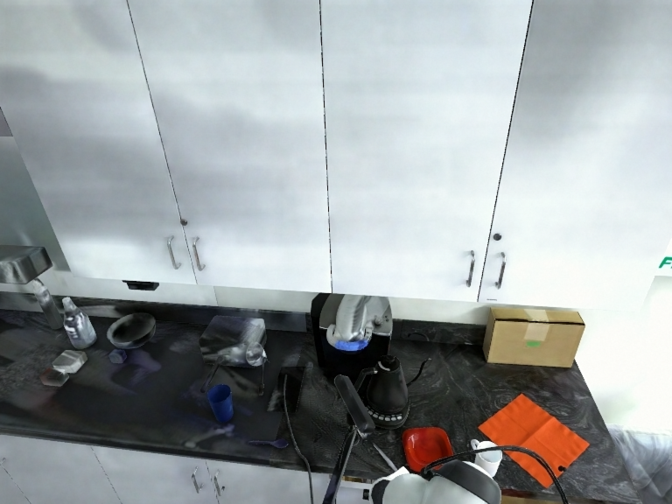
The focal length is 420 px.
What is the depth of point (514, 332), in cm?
157.3
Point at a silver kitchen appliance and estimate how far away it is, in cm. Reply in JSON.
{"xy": [242, 341], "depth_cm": 161.6}
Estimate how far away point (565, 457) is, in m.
1.31
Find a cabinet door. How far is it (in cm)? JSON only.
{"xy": [427, 194], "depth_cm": 111.5}
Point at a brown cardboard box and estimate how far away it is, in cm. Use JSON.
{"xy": [561, 346], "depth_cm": 157.9}
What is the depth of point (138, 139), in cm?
115.0
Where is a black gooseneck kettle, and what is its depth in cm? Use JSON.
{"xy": [387, 395], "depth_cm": 140.7}
